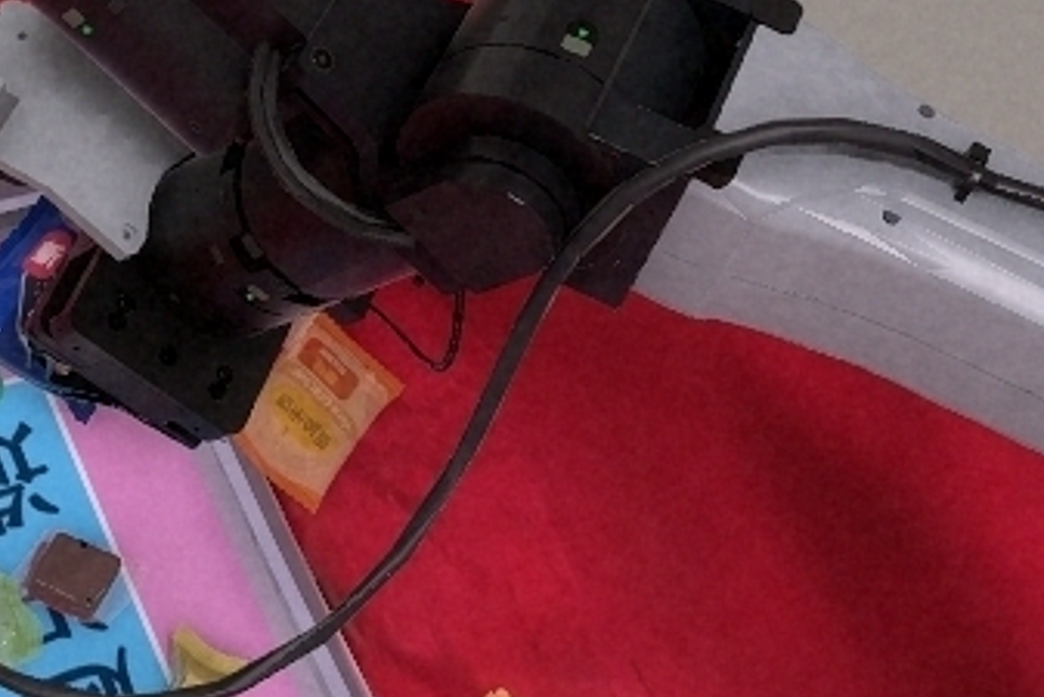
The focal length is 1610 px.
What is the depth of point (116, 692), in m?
0.596
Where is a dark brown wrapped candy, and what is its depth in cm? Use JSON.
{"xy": [72, 583], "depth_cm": 58.7}
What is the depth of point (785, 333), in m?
0.386
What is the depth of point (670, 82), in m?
0.370
